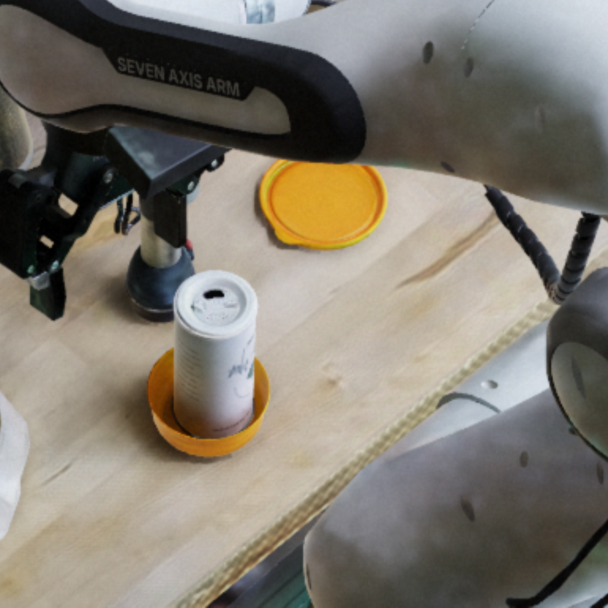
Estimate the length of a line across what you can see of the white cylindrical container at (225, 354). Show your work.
Physical size ~ 4.8 cm
Opposite edges: (174, 353), (254, 355)
Size in the image = sqrt((254 - 174)**2 + (355 - 353)**2) = 80 px
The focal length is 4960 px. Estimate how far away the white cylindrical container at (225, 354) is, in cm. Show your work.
Distance = focal length * physical size / size in the image = 4960 * 4.8 / 80 = 297.6 cm
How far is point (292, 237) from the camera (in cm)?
310.3
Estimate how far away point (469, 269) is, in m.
3.094
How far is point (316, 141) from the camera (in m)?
2.381
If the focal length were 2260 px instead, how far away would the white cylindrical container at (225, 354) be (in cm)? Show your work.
Distance = focal length * physical size / size in the image = 2260 * 4.8 / 80 = 135.6 cm
